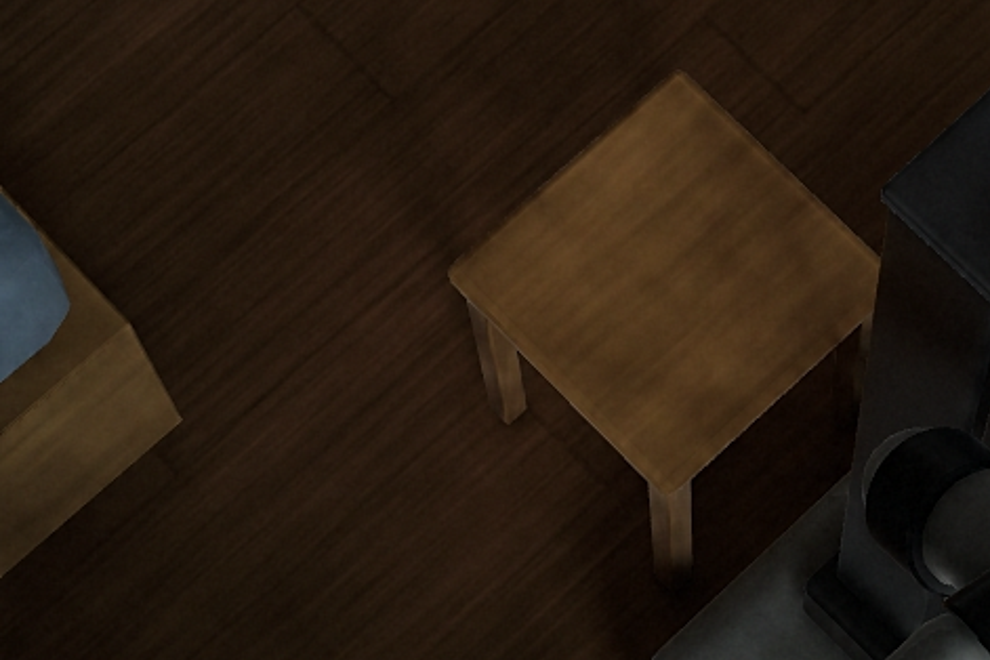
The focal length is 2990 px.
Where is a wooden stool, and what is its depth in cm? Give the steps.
Pixel: (612, 310)
Opposite edges: (580, 412), (814, 195)
Size in pixels = √((814 - 580)² + (412 - 195)²) = 319 px
Physical size ≈ 29.9 cm
Distance = focal length × physical size / size in pixels = 2990 × 29.9 / 319 = 280.3 cm
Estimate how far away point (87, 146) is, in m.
3.243
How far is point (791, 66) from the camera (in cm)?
326.7
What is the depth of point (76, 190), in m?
3.225
